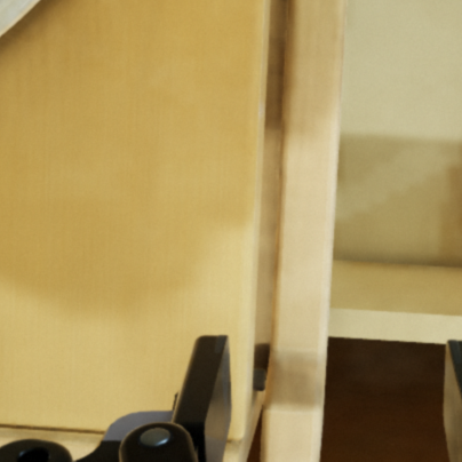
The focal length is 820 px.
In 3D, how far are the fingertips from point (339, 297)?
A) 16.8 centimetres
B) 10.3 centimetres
A
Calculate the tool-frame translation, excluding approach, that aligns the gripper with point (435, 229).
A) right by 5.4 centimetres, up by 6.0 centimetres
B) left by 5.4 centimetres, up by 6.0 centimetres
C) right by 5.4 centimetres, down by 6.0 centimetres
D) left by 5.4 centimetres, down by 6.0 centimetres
C
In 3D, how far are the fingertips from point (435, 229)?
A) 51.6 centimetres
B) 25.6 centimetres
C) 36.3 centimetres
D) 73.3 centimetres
B
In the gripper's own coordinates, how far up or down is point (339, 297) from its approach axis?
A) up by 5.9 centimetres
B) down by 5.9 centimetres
B
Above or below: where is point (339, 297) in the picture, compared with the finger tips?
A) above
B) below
A
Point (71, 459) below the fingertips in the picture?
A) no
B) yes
B
